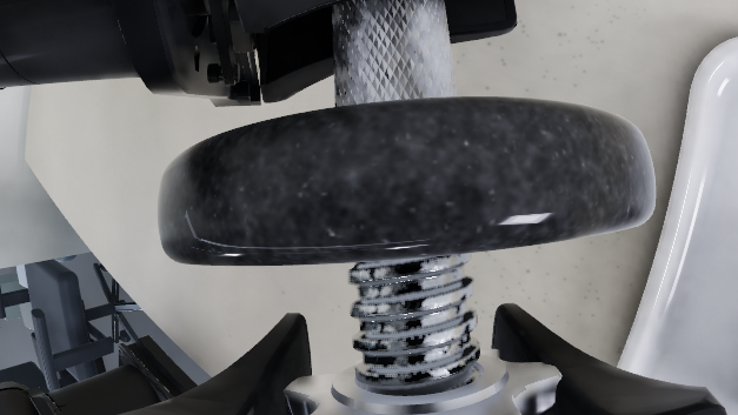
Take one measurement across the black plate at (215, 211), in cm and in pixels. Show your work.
Actual size ≈ 1.5 cm
Edges: (398, 99), (411, 258)
Size in the image = sqrt((411 - 398)^2 + (258 - 99)^2) = 160 px
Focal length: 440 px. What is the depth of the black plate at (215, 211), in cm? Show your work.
Distance from the camera = focal length * actual size / size in the image = 440 * 1.5 / 160 = 4.1 cm
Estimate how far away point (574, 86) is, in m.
0.188
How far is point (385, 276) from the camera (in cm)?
7.1
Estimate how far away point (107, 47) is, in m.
0.070
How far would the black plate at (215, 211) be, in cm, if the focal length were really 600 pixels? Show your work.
Distance from the camera = focal length * actual size / size in the image = 600 * 1.5 / 160 = 5.6 cm
